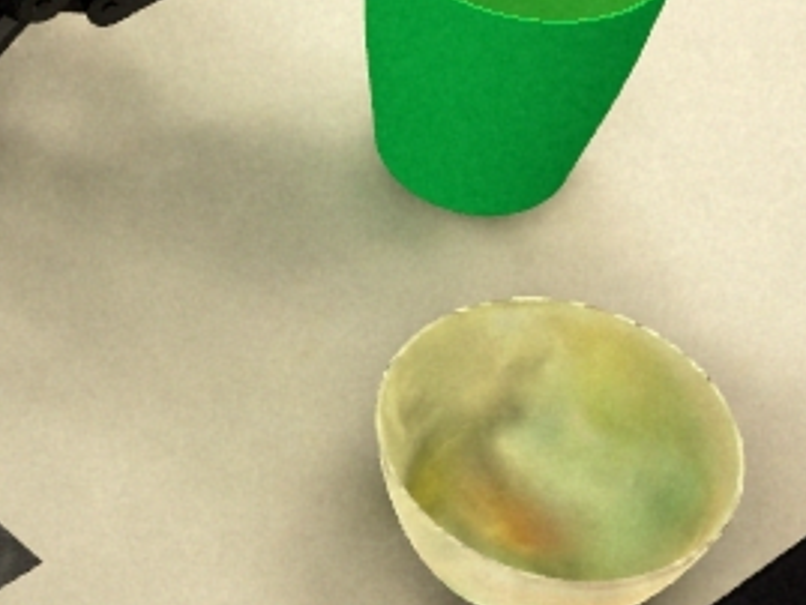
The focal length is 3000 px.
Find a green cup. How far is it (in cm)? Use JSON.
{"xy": [504, 64], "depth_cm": 70.9}
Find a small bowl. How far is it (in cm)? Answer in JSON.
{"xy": [600, 441], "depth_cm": 69.8}
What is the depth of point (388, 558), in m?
0.676
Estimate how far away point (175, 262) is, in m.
0.734
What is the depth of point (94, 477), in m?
0.681
